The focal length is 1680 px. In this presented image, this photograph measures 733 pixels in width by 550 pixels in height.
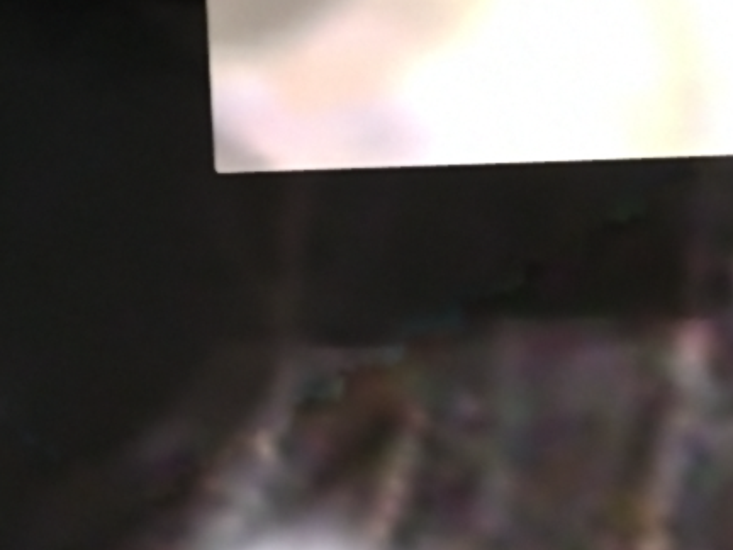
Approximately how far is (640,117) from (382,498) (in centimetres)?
9.2

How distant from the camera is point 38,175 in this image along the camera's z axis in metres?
0.21

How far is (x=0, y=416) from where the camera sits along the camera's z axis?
0.22m

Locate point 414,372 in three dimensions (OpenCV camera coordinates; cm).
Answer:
(0.6, 1.3, 22.3)

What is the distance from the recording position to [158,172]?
0.682 ft

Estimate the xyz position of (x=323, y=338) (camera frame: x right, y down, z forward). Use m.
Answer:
(-0.006, 0.008, 0.220)

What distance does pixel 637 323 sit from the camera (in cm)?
22.2

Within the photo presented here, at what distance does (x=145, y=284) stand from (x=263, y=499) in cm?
3.7

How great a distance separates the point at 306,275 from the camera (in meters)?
0.22

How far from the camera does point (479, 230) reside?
214mm

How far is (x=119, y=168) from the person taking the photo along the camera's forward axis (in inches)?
8.16

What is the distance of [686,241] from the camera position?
0.712 feet

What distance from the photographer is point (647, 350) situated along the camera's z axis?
224 mm

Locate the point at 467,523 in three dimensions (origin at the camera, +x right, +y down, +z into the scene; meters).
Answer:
(0.014, 0.034, 0.235)
